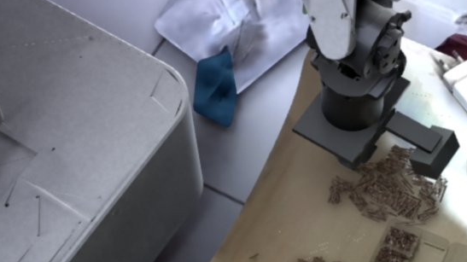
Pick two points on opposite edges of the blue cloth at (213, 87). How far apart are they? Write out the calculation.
True size ≈ 5.1 cm
Endpoints: (194, 85), (236, 90)
Size in pixels = √((236 − 194)² + (90 − 85)²) = 42 px
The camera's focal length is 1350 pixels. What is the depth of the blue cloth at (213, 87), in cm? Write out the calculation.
Depth = focal length × true size ÷ size in pixels = 1350 × 5.1 ÷ 42 = 163.9 cm
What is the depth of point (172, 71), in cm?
139.3
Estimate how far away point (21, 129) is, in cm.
136.6
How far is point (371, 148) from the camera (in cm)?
125.6
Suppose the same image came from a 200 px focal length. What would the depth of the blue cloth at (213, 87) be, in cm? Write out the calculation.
Depth = focal length × true size ÷ size in pixels = 200 × 5.1 ÷ 42 = 24.3 cm
